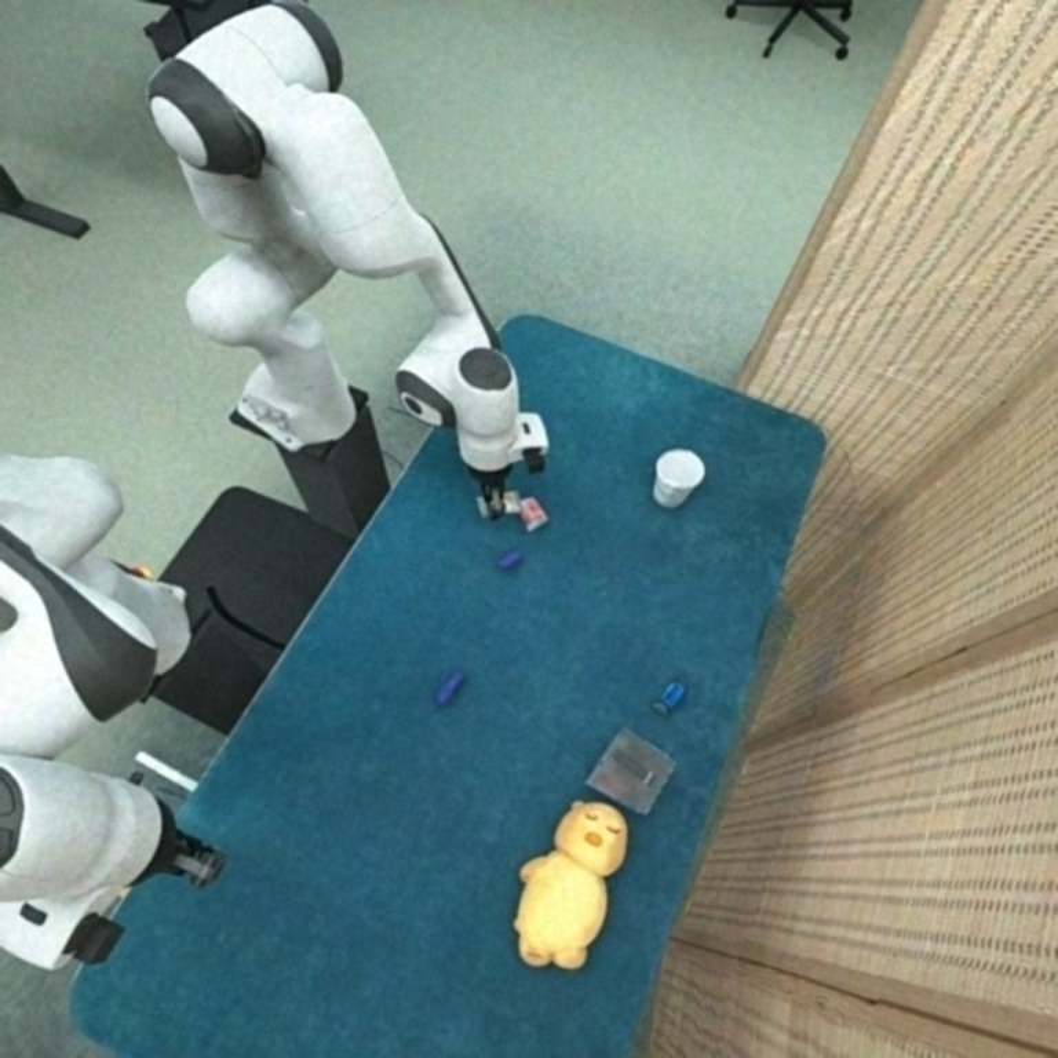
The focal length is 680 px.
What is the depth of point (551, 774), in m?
1.037
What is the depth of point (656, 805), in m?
1.024
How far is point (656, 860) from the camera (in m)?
0.989
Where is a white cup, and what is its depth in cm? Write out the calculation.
Pixel: (670, 486)
Edge pixels: (655, 498), (692, 454)
Apparent size = √((692 - 655)² + (498 - 454)²) = 57 px
Actual size ≈ 10.7 cm
Distance = focal length × actual size / apparent size = 680 × 10.7 / 57 = 127.6 cm
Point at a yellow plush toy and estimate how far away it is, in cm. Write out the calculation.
Pixel: (594, 839)
Edge pixels: (521, 869), (606, 896)
Apparent size = √((606 - 521)² + (896 - 869)²) = 89 px
Actual size ≈ 11.9 cm
Distance = focal length × actual size / apparent size = 680 × 11.9 / 89 = 90.9 cm
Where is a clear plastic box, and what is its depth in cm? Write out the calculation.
Pixel: (615, 772)
Edge pixels: (603, 755), (661, 789)
Apparent size = √((661 - 603)² + (789 - 755)²) = 67 px
Actual size ≈ 9.0 cm
Distance = focal length × actual size / apparent size = 680 × 9.0 / 67 = 91.3 cm
